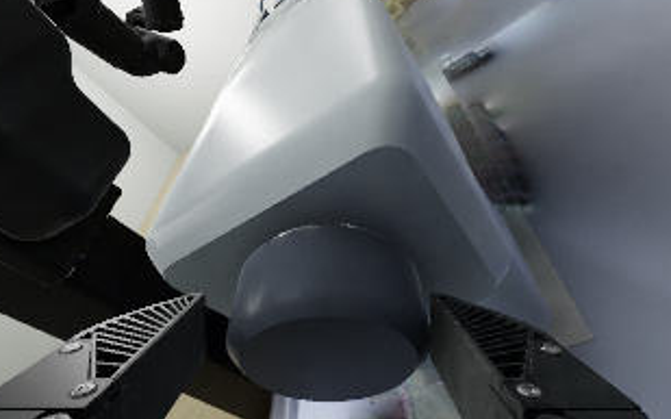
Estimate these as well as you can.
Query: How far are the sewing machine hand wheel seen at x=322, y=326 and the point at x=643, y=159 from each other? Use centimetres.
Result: 33.6
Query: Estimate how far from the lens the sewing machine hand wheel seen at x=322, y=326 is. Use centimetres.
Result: 11.8
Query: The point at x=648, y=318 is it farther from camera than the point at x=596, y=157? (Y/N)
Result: N
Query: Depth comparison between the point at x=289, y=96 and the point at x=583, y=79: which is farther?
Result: point at x=583, y=79
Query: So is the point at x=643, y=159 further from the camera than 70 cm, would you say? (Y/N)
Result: N
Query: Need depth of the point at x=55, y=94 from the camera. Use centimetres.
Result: 44.8
